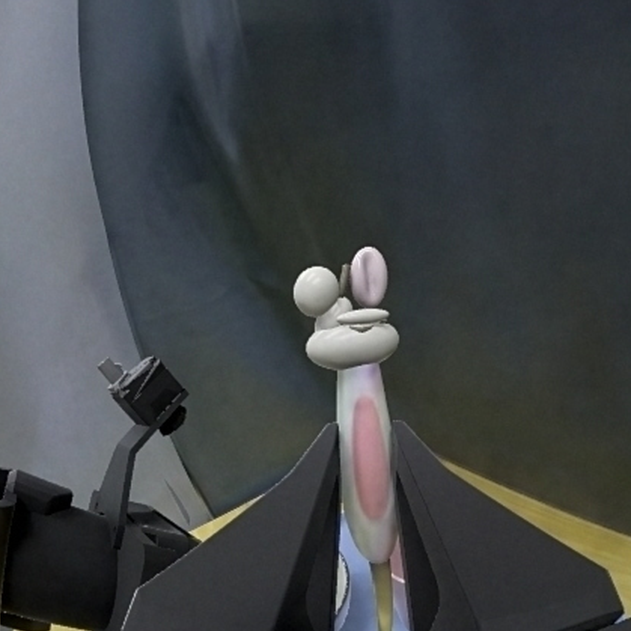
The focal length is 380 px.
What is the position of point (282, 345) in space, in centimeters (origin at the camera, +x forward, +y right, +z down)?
(48.1, -4.3, 3.8)

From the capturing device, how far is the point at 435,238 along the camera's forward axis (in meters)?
0.274

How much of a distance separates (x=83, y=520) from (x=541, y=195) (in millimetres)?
265

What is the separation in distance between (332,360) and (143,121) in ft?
1.241

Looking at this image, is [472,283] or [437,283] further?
[437,283]

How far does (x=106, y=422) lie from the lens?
0.362 m

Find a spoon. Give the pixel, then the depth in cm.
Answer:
[350, 347], 10.0 cm

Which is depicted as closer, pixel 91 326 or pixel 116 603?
pixel 116 603

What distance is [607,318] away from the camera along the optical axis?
0.163 m

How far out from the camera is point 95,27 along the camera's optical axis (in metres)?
0.298

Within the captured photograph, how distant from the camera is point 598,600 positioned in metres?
0.025

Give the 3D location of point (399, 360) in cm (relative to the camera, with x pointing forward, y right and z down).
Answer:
(37.0, 8.4, 4.5)

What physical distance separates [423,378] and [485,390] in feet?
0.247

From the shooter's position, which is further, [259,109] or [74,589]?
[259,109]

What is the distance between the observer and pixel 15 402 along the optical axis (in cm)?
32.0

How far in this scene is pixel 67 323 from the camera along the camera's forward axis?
0.331 metres

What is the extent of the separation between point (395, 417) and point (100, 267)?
15.30 inches

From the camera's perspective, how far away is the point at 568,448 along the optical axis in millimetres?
233
